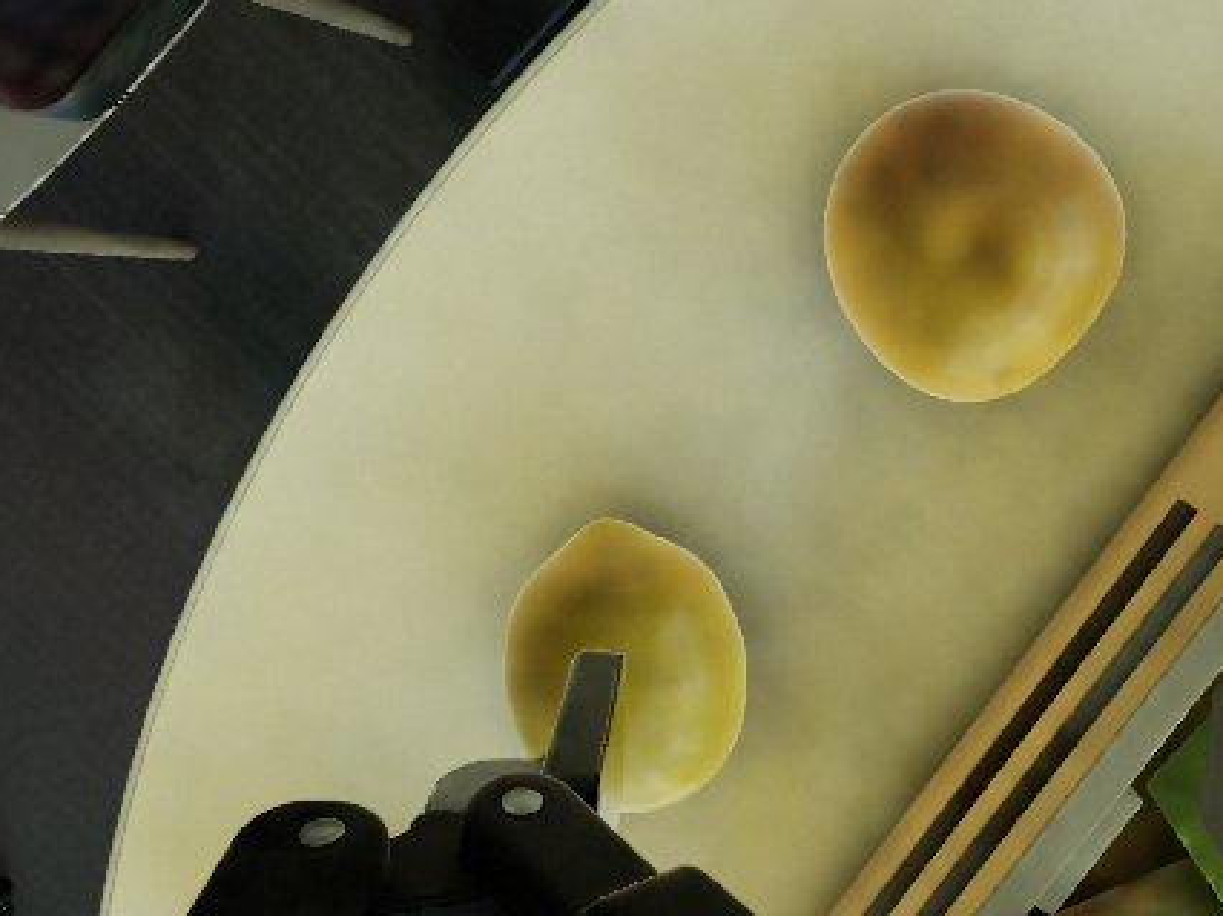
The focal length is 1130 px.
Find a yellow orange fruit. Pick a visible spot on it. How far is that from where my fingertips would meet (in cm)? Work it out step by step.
Where the fingertips would meet: pixel (915, 704), depth ≈ 16.8 cm
Yellow orange fruit: pixel (986, 193), depth ≈ 20.6 cm
Ahead = object depth − fingertip depth = 20.6 − 16.8 = 3.8 cm
Right of the fingertips ≈ 2.1 cm
Down from the fingertips ≈ -8.3 cm
Total distance = √(ahead² + right² + down²) = √(3.8² + 2.1² + (-8.3)²) = 9.4 cm
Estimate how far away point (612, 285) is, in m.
0.266
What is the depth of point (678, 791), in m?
0.236
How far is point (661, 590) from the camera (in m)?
0.233
